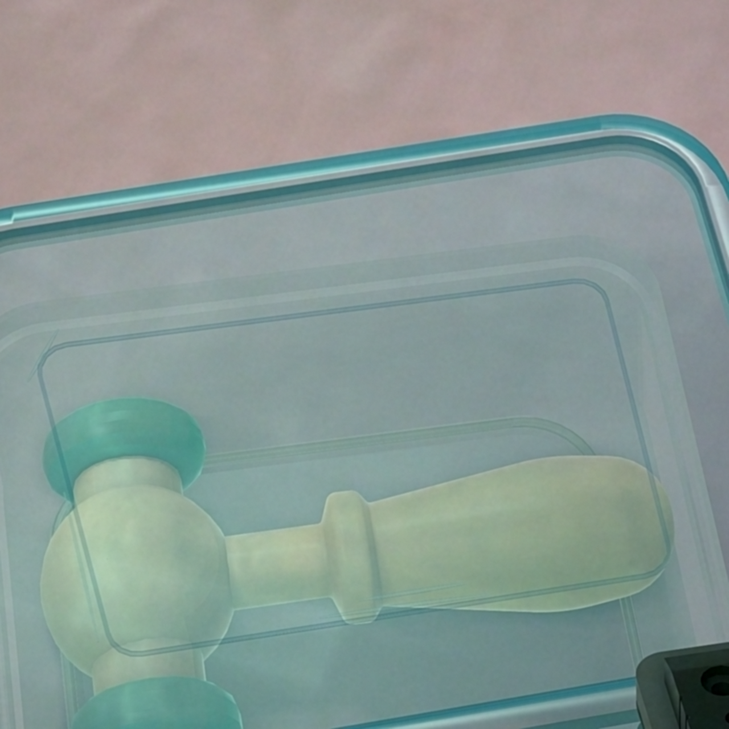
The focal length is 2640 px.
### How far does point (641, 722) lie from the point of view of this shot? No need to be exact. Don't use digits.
Forty-one centimetres.

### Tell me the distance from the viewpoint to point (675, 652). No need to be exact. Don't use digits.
Forty-one centimetres.

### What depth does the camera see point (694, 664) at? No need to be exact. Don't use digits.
Forty centimetres.

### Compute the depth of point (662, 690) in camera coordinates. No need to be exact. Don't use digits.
Forty centimetres.

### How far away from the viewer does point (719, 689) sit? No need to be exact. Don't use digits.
Forty centimetres.

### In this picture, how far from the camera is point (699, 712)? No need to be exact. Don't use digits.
Thirty-nine centimetres.

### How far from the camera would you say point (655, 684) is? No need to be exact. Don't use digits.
Forty centimetres.

